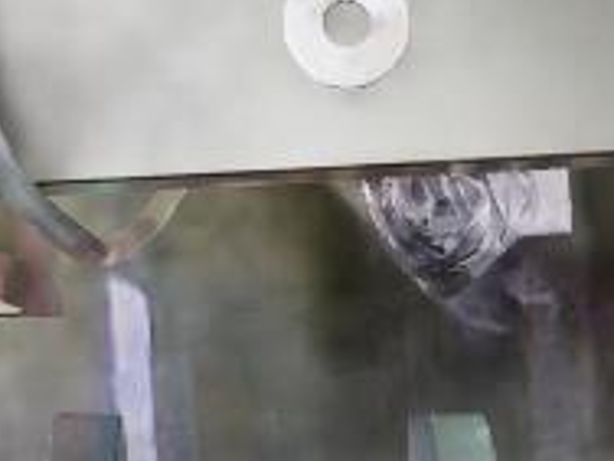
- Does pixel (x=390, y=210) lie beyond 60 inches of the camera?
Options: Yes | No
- No
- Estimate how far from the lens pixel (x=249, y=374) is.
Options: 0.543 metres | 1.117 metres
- 1.117 metres
